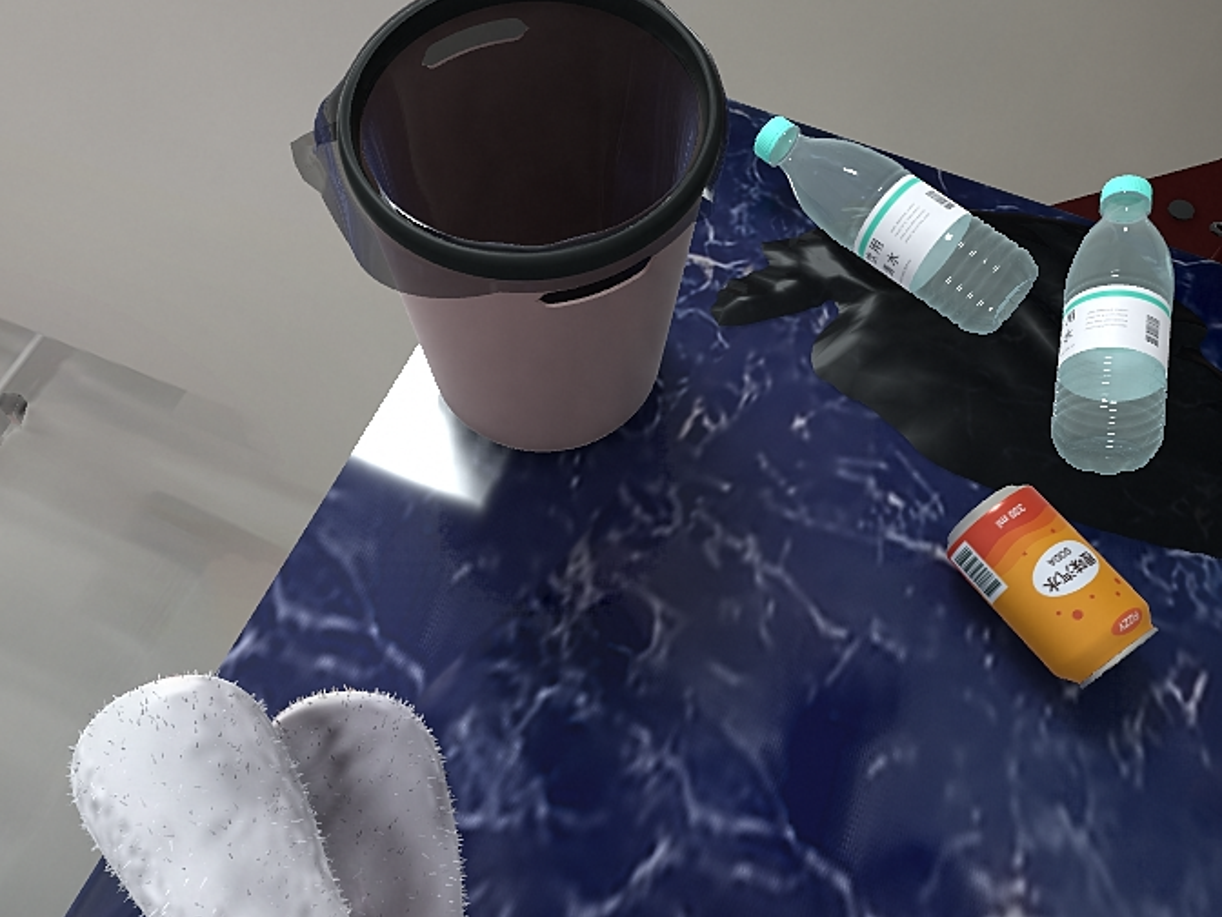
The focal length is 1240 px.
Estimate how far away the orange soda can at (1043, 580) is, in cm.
67.6
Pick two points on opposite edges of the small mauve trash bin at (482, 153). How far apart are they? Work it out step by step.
Real span ≈ 20.0 cm
Edges: (396, 290), (721, 83)
Span in pixels = √((721 − 396)² + (290 − 83)²) = 385 px
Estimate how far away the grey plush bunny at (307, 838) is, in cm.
62.2
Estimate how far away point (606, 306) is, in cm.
65.9
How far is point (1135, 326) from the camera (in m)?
0.765
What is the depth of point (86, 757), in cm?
59.0
